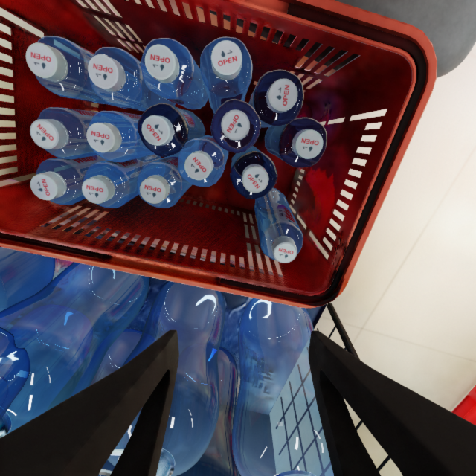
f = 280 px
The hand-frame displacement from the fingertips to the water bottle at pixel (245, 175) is 0.6 cm to the right, 3.5 cm up and 23.4 cm forward.
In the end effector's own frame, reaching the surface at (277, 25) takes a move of 3.6 cm to the right, 17.9 cm up and 23.5 cm forward.
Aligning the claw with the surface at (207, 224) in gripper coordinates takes 5.6 cm to the left and 6.5 cm down.
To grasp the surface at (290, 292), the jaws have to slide right.
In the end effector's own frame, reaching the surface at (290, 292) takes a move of 6.7 cm to the right, 11.7 cm down and 22.7 cm forward.
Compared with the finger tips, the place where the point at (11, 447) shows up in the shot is lower.
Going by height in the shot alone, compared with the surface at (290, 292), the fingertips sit lower.
